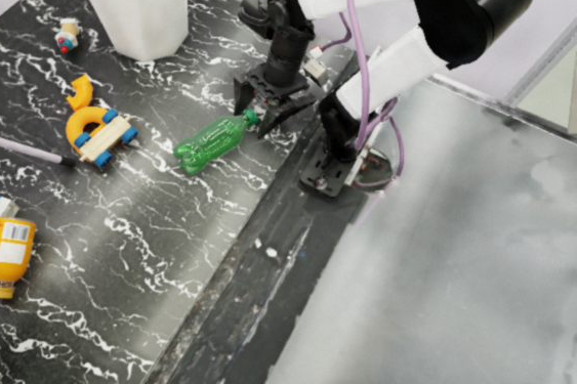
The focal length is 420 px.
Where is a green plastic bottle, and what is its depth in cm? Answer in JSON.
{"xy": [214, 136], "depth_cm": 71.9}
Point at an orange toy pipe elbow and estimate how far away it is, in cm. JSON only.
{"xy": [82, 91], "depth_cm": 79.4}
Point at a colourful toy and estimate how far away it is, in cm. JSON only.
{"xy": [104, 135], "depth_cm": 74.0}
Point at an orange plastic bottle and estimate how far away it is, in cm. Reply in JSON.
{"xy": [2, 270], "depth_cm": 61.3}
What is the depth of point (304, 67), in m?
0.76
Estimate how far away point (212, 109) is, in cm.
81.8
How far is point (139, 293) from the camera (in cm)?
65.6
